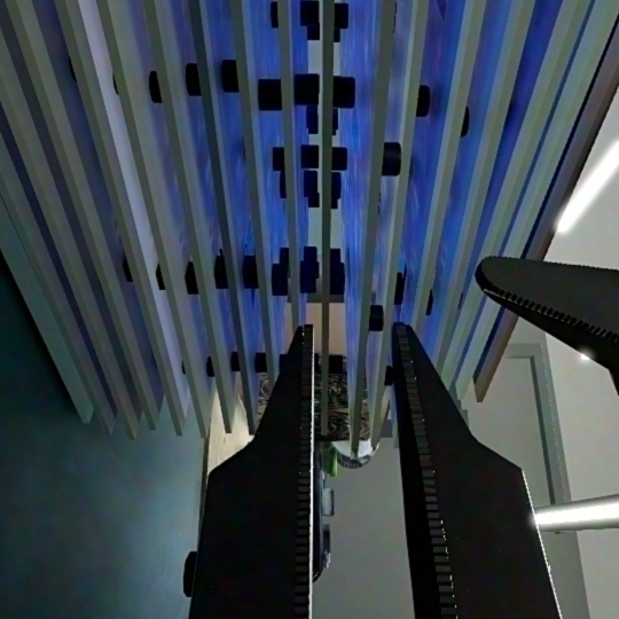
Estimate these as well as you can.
From the lens, the spot at (404, 397) is about 3.8 inches away.
The spot at (85, 69) appears at a camera distance of 3.8 inches.
The spot at (455, 532) is at a depth of 2.9 inches.
